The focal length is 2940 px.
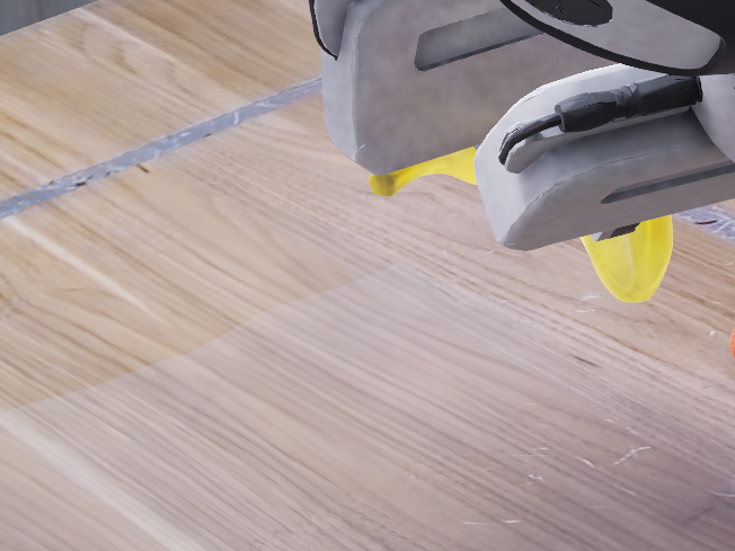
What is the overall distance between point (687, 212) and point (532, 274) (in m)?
0.094

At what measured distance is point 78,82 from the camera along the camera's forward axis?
1.726 meters

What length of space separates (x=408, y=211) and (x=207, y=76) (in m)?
0.235

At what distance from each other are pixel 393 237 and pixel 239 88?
22.7 cm

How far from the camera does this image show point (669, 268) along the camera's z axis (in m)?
1.433

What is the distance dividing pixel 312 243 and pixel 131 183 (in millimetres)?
139

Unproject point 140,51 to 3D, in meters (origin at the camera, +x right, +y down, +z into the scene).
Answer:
(-0.136, -0.134, 1.757)

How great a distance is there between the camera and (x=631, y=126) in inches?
36.15

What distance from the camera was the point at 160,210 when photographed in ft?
5.122

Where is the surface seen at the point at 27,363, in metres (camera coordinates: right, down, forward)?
(-0.164, 0.042, 1.429)

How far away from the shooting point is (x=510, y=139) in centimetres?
91.0

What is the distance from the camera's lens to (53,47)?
1.778 metres

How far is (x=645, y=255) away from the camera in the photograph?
1109 mm

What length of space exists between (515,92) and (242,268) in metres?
0.372

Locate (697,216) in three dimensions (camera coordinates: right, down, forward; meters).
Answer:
(0.166, -0.029, 1.478)

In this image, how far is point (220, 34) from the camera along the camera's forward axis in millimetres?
1764

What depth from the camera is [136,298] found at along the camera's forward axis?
1.476 m

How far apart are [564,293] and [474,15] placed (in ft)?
1.065
